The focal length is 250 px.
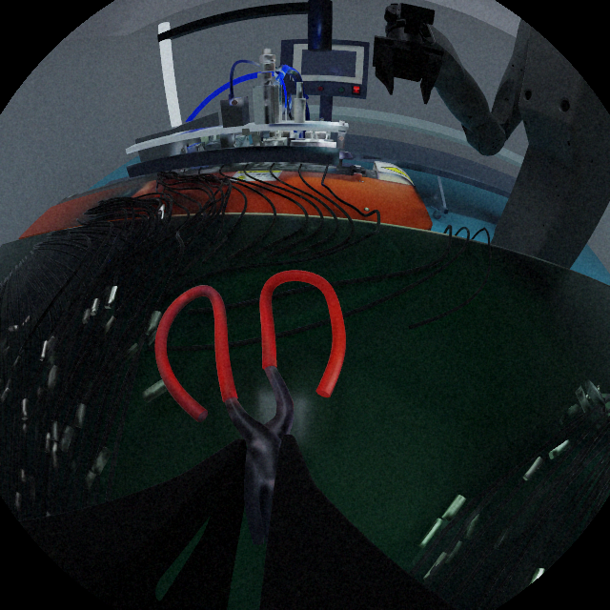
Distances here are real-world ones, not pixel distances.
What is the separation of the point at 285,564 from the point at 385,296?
18.8 cm

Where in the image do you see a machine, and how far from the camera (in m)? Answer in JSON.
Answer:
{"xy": [168, 153], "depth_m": 0.396}

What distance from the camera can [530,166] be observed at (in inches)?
12.91

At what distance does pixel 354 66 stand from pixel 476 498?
860mm

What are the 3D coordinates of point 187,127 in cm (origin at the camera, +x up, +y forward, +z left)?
(38.9, 40.1, 25.8)

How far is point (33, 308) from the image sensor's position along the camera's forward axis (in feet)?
0.53

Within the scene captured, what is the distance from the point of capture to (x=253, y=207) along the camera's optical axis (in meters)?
0.29

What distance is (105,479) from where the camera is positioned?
0.301 ft

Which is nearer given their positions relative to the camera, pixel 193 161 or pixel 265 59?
pixel 265 59

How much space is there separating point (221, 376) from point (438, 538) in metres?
0.14

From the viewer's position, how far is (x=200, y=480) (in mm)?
40

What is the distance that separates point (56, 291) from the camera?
18.7 cm

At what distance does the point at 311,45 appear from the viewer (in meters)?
0.25

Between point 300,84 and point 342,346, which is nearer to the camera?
point 342,346

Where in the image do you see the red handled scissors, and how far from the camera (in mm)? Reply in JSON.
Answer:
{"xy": [258, 471], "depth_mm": 66}

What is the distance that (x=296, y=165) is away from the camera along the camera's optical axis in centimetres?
41.3

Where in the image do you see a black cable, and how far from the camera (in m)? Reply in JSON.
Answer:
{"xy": [336, 251], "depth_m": 0.207}

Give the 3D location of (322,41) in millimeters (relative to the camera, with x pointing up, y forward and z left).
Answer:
(439, 242, -29)

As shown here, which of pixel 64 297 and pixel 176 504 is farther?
pixel 64 297

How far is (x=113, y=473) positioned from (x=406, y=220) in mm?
368
